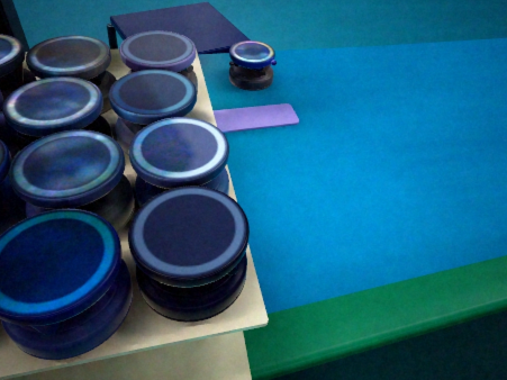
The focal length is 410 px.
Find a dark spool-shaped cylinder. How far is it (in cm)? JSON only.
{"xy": [186, 237], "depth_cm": 20.6}
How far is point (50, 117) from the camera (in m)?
0.263
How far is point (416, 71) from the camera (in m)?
0.637
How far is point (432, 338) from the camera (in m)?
0.340
